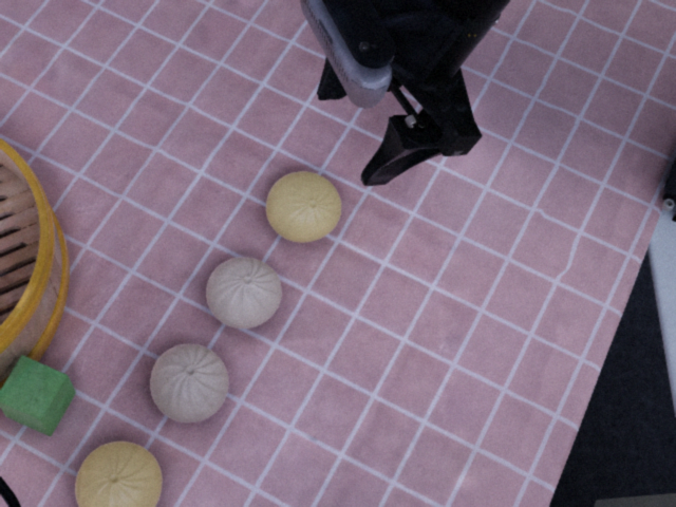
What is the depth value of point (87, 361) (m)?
0.727m
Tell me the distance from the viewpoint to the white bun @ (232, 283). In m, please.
0.716m
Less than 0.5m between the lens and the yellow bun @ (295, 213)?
nope
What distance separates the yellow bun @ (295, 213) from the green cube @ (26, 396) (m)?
0.219m
